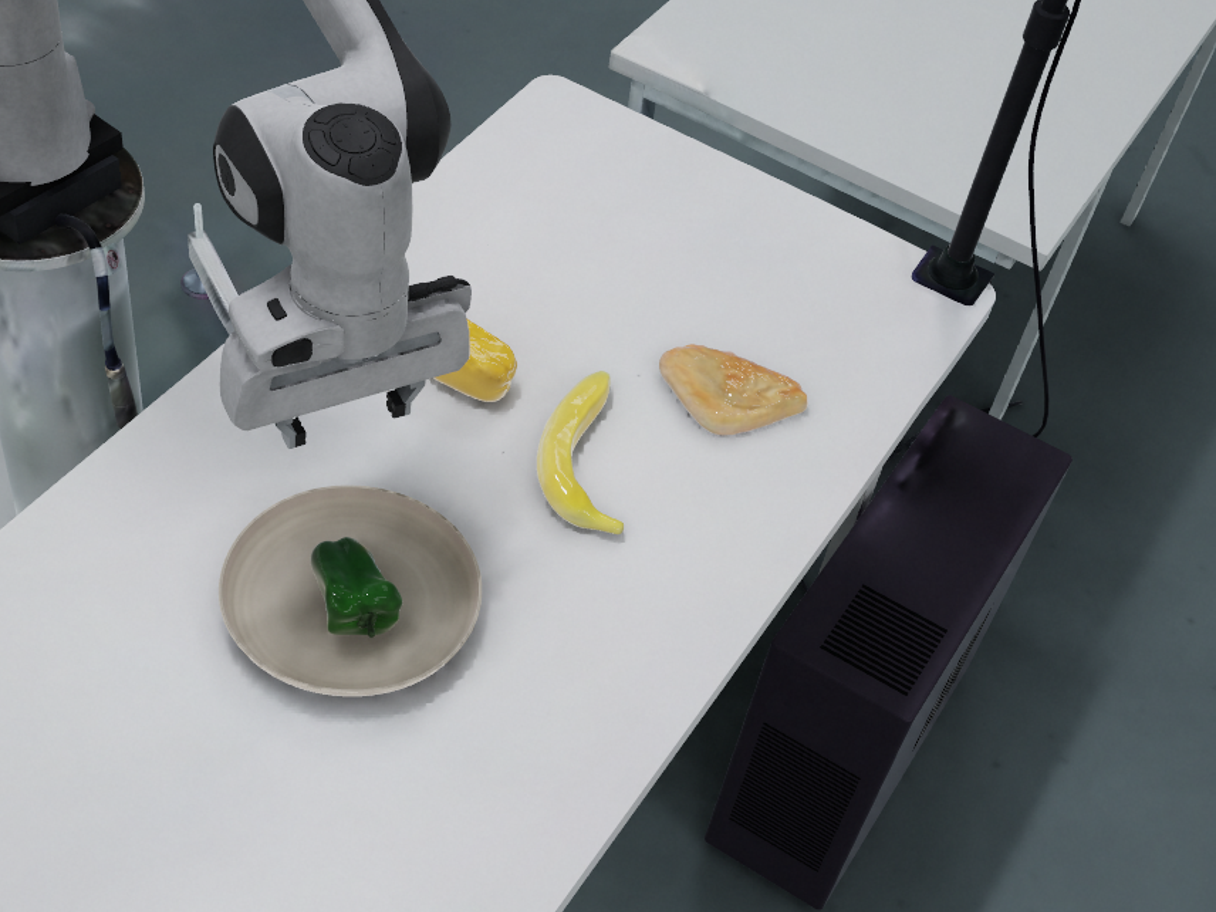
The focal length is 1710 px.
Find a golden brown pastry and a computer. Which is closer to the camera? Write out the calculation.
Golden brown pastry: at (769, 397), depth ≈ 167.9 cm
Computer: at (980, 489), depth ≈ 211.7 cm
Comparison: 167.9 < 211.7
Answer: golden brown pastry
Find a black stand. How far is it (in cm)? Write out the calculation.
Pixel: (970, 277)
Opposite edges: (922, 257), (985, 287)
Size in the image = sqrt((985 - 922)^2 + (287 - 257)^2) = 70 px
Real size ≈ 7.7 cm
Depth = focal length * real size / size in the image = 1710 * 7.7 / 70 = 188.1 cm
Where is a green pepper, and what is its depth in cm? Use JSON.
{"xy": [341, 590], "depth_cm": 141.9}
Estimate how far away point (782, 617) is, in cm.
254.8
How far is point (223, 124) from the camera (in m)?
1.242
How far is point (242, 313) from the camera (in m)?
1.268
